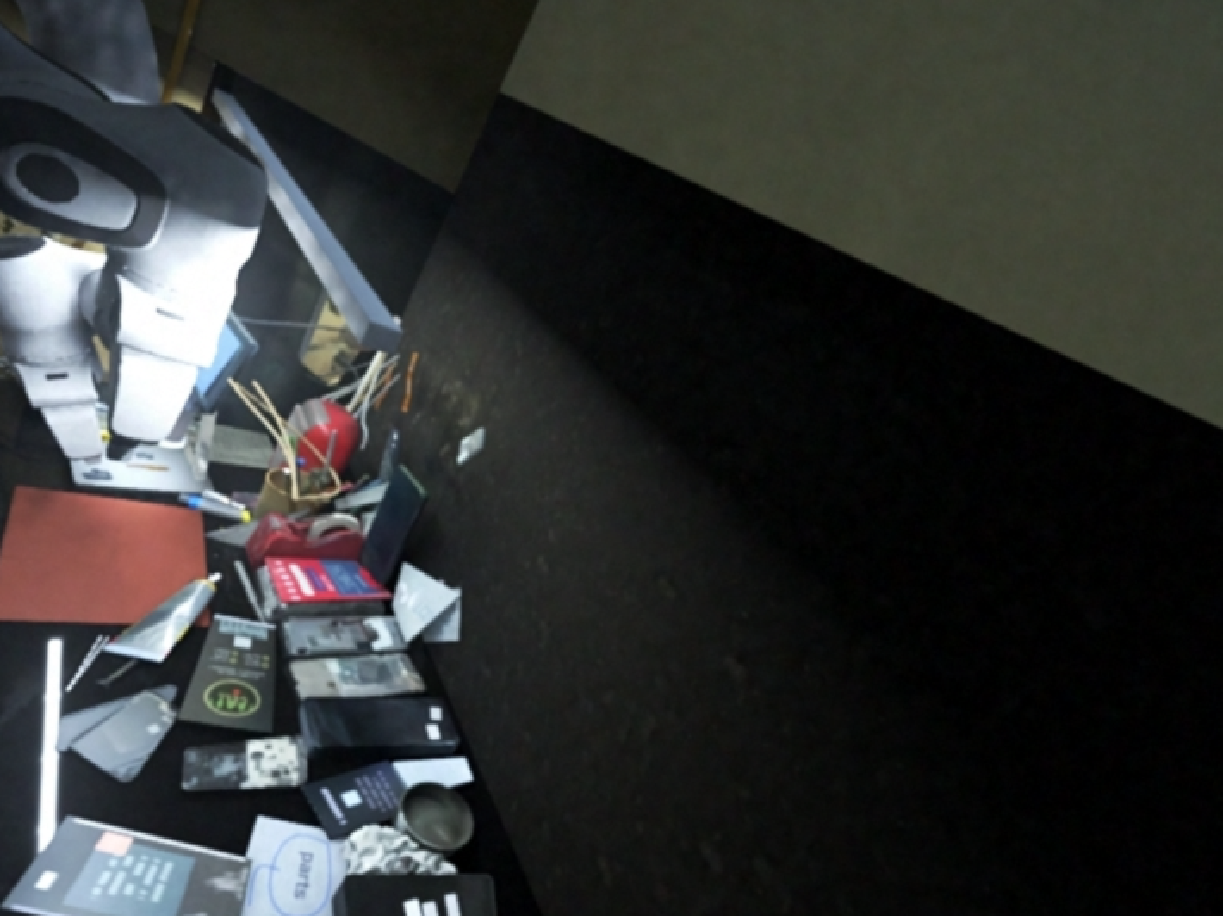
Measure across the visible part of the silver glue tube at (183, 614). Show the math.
Actual size ≈ 13.0 cm
Edge pixels: (129, 655), (215, 591)
Apparent size = √((215 − 129)² + (655 − 591)²) = 107 px
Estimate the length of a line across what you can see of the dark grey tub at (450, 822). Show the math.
Actual size ≈ 9.4 cm
Edge pixels: (403, 795), (466, 841)
Apparent size = √((466 − 403)² + (841 − 795)²) = 78 px
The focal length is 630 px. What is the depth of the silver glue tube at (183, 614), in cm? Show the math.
Depth = focal length × actual size / apparent size = 630 × 13.0 / 107 = 76.5 cm
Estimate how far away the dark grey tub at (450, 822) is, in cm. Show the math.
Depth = focal length × actual size / apparent size = 630 × 9.4 / 78 = 75.9 cm
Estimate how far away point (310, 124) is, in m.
1.033
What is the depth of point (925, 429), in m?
0.535
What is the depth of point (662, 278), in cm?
78.5
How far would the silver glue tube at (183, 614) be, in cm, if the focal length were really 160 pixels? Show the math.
Depth = focal length × actual size / apparent size = 160 × 13.0 / 107 = 19.4 cm
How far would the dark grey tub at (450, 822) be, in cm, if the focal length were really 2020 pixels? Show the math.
Depth = focal length × actual size / apparent size = 2020 × 9.4 / 78 = 243.4 cm
